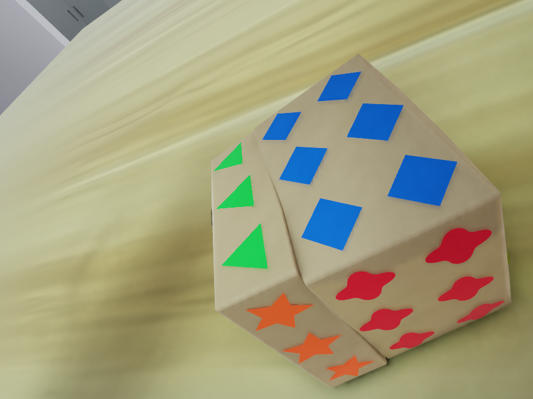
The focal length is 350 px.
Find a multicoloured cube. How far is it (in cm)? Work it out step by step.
Pixel: (332, 206)
Opposite edges: (233, 323), (466, 155)
Apparent size = √((466 − 233)² + (323 − 155)²) = 287 px
True size ≈ 5.4 cm
Depth = focal length × true size ÷ apparent size = 350 × 5.4 ÷ 287 = 6.6 cm
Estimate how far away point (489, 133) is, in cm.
12.7
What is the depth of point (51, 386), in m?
0.163
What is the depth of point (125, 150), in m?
0.298
